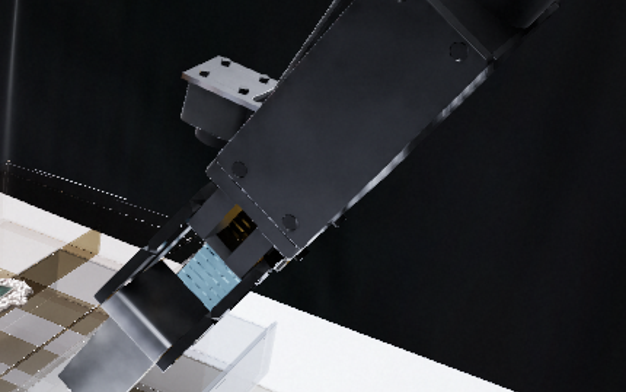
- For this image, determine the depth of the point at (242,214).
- 0.38 m
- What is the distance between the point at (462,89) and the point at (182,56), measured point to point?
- 1.30 m
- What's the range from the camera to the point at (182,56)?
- 1.58 m
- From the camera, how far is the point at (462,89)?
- 0.32 m
